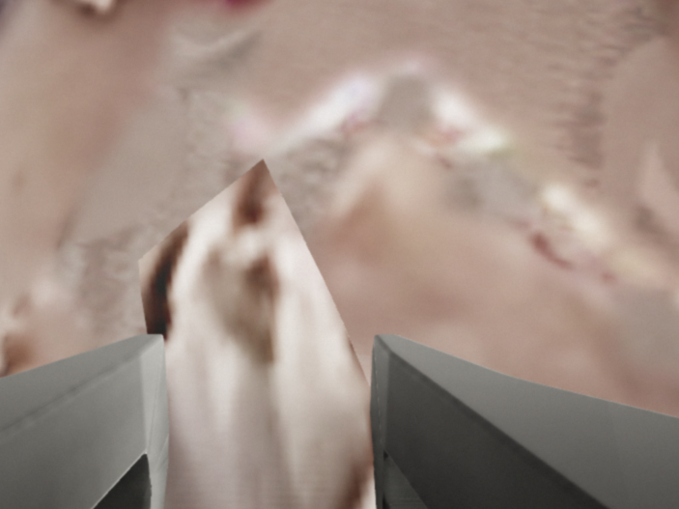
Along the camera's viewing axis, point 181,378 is 12.1 cm out.
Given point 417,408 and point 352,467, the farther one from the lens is point 352,467.
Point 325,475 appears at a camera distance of 10.6 cm.
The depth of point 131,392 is 8.6 cm.
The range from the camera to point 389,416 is 9.1 cm.
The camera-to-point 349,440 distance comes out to 10.9 cm.
